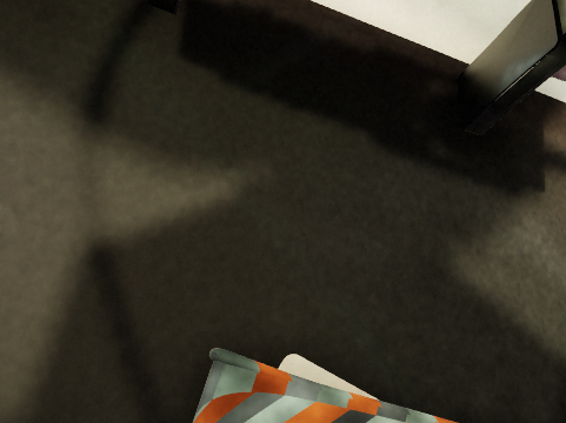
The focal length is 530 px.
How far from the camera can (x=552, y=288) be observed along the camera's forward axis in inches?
6.39

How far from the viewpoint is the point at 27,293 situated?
117 mm

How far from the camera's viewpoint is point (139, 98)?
0.454 ft

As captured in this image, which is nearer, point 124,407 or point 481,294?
point 124,407

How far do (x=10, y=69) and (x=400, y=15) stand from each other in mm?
122

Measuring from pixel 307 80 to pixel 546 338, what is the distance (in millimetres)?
105

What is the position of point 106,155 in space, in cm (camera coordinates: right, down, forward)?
(-4.3, -1.4, 13.1)

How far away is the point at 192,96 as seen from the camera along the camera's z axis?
143 mm

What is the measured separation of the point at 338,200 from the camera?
0.485ft

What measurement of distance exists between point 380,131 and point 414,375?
71mm

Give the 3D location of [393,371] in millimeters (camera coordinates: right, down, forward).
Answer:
(29, 42, 138)

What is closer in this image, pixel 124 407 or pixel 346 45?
pixel 124 407

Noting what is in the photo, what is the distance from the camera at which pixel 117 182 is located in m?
0.130

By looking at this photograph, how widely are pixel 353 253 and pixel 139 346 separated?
60 millimetres

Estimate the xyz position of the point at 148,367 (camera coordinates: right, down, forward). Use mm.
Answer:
(-30, 35, 120)

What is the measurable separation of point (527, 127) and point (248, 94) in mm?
98

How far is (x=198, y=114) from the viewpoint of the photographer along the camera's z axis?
14.2 cm

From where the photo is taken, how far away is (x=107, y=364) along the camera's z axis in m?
0.118

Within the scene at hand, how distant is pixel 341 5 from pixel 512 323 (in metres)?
0.113

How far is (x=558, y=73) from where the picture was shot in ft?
0.441
